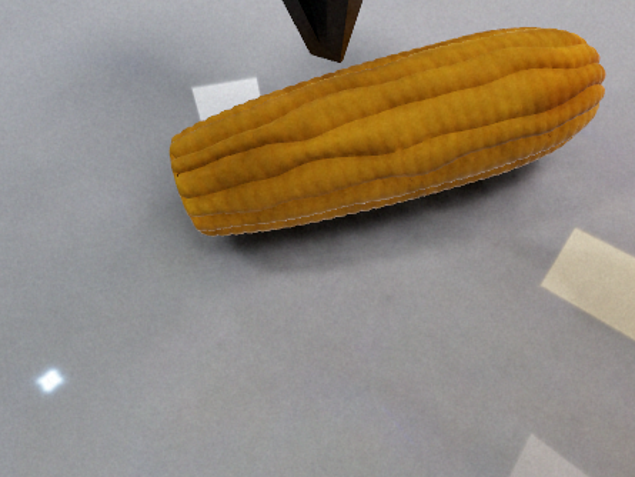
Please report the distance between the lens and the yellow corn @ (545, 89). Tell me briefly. Depth: 11.9 centimeters.
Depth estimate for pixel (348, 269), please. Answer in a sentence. I'd say 14.1 centimeters.
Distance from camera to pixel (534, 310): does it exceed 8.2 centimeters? Yes
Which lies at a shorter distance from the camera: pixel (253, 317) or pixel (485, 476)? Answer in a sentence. It's pixel (485, 476).
